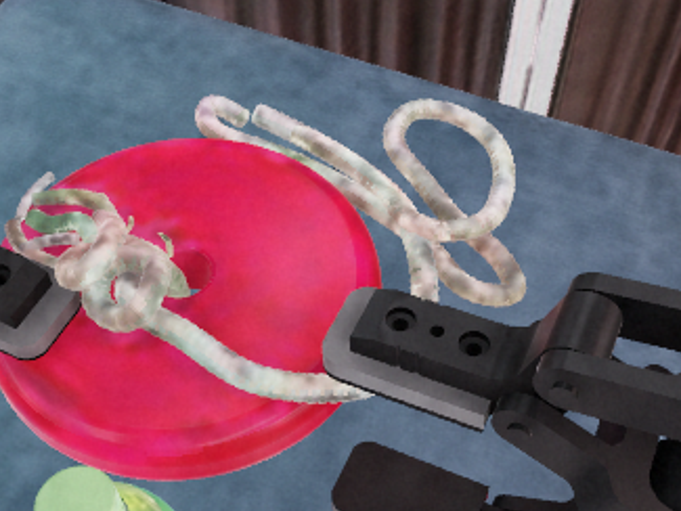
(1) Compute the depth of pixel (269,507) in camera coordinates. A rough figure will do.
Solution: 23 inches, roughly.
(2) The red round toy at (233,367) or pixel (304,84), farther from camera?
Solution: Probably pixel (304,84).
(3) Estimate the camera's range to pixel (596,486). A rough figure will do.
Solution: The depth is 8 inches.
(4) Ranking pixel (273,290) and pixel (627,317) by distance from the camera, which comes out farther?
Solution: Farther: pixel (273,290)
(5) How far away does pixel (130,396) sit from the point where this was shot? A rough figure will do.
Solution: Estimated at 9 inches.
